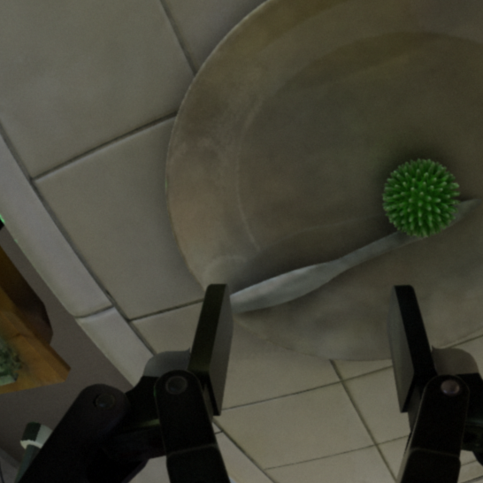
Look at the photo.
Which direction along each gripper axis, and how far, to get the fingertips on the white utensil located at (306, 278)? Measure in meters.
Go 0.001 m left, 0.044 m down and 0.065 m forward.
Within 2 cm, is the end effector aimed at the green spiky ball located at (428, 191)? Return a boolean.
False
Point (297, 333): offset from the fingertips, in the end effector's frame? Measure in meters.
The TCP reaches point (297, 333) after a tool-frame translation of 0.006 m left, 0.086 m down and 0.066 m forward.
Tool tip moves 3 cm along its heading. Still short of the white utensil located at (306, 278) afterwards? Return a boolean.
True
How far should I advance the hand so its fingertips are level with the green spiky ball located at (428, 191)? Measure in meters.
Still 0.060 m.
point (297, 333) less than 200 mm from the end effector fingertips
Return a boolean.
True
